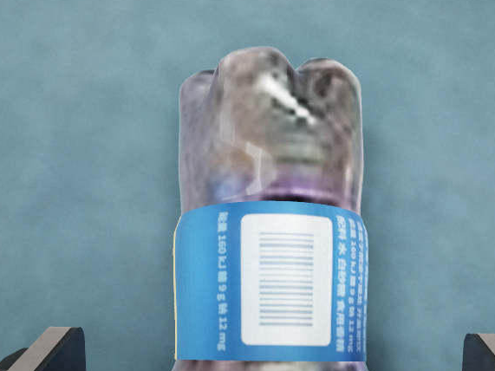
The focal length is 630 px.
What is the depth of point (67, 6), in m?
0.25
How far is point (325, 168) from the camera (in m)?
0.17
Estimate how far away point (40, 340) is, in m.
0.13
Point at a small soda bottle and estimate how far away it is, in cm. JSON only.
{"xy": [299, 239], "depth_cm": 16.0}
